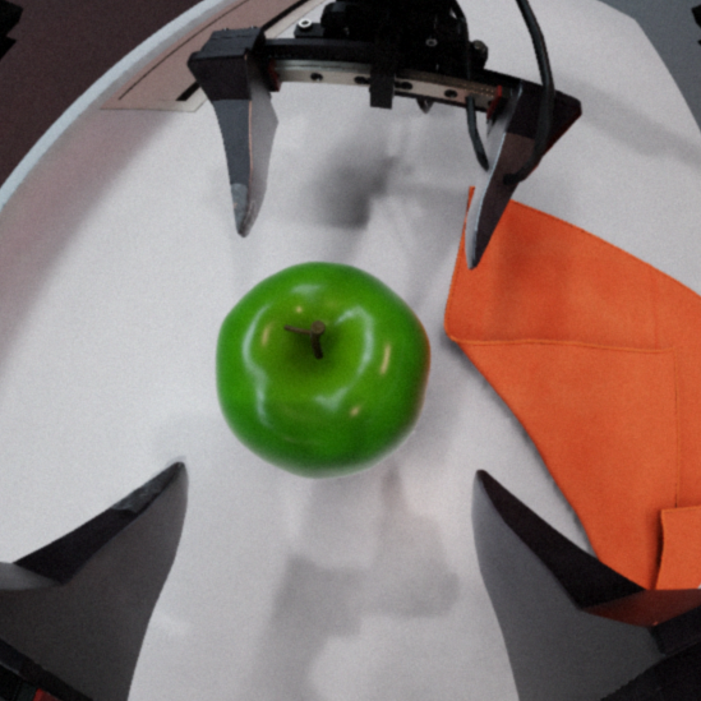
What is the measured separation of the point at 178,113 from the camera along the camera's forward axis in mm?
264

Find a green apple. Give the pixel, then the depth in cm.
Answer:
[309,345], 12.9 cm

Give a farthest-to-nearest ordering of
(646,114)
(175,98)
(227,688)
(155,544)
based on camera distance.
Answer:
(646,114) → (175,98) → (227,688) → (155,544)

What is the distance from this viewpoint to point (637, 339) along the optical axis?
203mm

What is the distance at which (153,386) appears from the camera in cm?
18.7

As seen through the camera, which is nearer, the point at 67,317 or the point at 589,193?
the point at 67,317

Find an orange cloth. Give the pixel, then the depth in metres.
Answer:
[633,376], 0.182 metres

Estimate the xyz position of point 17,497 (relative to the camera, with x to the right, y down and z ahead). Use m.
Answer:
(-0.202, 0.087, 0.160)

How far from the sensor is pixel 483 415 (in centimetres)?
18.7

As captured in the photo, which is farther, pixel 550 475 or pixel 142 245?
pixel 142 245

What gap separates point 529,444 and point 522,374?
0.126ft

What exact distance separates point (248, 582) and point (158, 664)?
0.076 m

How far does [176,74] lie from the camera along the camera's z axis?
0.937 ft

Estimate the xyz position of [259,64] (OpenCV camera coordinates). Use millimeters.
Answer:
(-40, -126, 135)

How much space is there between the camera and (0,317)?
19.8cm

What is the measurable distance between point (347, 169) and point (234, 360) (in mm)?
177

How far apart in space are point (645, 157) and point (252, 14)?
47.1 cm

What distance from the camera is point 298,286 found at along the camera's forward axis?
0.126 metres

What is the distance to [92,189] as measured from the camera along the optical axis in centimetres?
23.5
